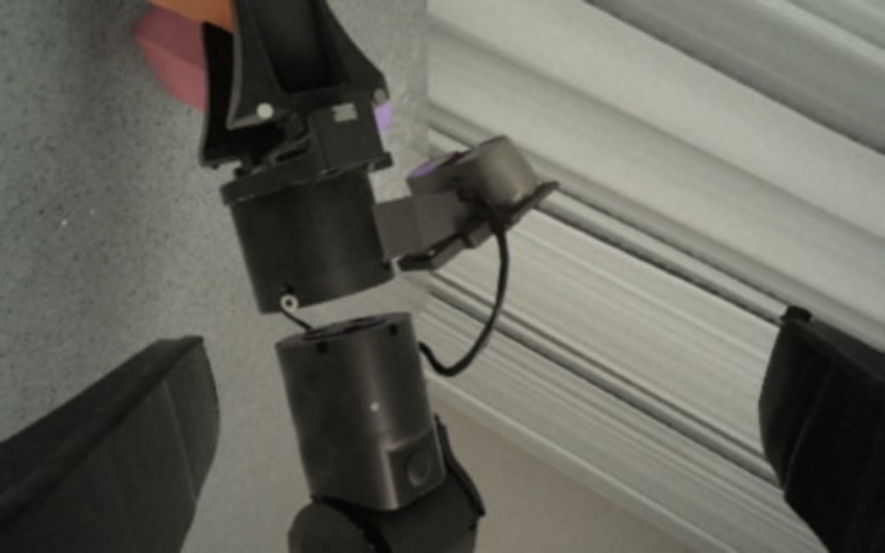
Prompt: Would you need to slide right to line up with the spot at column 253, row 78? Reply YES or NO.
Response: NO

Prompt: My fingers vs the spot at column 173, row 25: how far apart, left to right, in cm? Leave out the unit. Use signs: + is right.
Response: -16.0

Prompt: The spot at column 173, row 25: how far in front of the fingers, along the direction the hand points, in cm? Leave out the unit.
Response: 32.3

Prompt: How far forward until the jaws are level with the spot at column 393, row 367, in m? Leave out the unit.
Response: 0.129

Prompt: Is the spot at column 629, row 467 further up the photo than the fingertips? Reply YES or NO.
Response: NO

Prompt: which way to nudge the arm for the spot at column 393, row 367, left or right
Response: left

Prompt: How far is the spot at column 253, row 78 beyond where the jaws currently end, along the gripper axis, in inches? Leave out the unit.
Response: 5.3

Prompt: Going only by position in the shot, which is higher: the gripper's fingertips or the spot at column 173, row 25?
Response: the spot at column 173, row 25

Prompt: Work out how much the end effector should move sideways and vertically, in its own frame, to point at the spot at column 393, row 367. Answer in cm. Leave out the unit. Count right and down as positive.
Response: -2.7, 8.5

